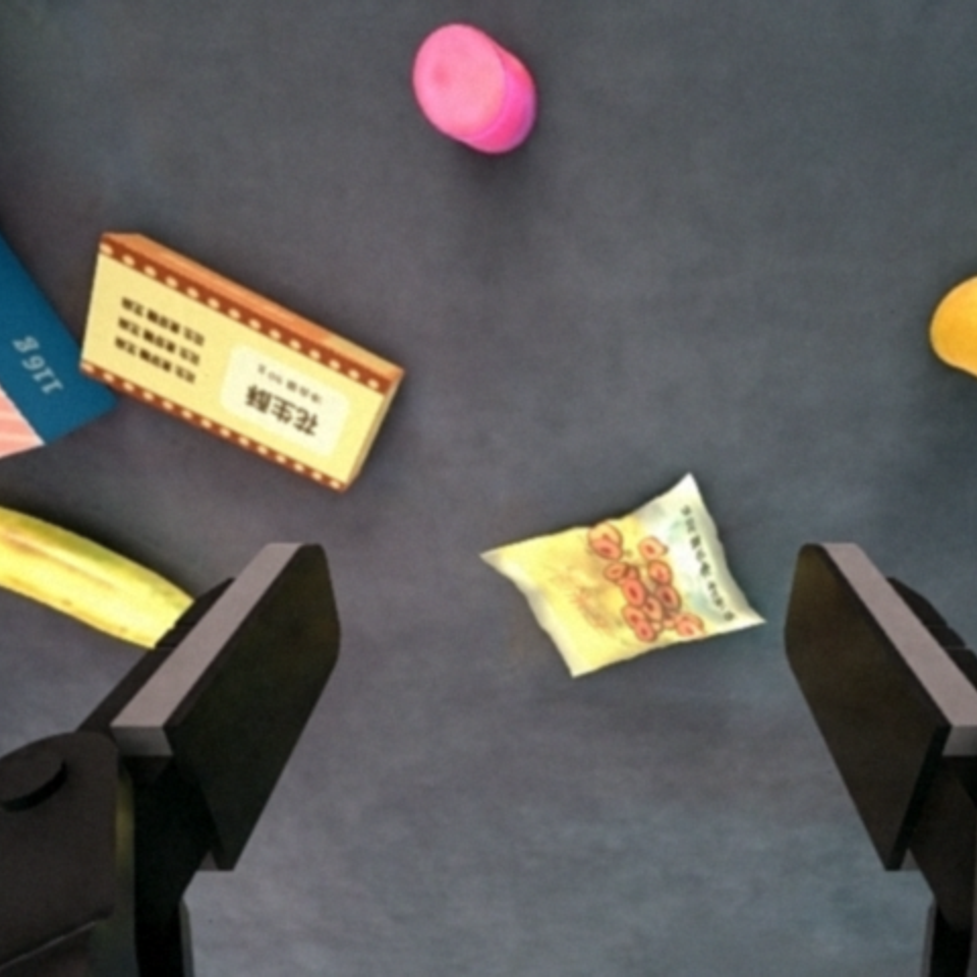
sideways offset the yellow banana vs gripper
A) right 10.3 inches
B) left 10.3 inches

B)

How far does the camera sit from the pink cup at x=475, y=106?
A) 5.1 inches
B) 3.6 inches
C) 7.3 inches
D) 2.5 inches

C)

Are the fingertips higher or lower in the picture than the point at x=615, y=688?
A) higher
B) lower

A)

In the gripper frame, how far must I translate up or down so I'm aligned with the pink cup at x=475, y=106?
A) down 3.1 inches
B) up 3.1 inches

B)

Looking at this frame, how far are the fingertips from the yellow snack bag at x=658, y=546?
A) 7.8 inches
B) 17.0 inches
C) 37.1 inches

A)

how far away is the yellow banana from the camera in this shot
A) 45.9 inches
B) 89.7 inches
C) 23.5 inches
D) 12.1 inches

D)

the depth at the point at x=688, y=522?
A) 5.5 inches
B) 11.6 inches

B)

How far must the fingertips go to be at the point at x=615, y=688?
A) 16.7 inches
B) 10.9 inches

B)

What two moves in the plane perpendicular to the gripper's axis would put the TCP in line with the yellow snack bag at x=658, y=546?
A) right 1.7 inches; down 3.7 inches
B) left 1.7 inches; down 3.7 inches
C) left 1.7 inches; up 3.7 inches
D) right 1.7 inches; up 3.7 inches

A)

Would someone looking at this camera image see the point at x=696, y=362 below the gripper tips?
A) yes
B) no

B)

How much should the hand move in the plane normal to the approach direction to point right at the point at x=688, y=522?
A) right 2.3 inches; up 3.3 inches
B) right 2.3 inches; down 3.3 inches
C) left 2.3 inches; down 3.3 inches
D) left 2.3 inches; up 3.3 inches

B)

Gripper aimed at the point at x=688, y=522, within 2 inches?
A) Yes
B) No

B)

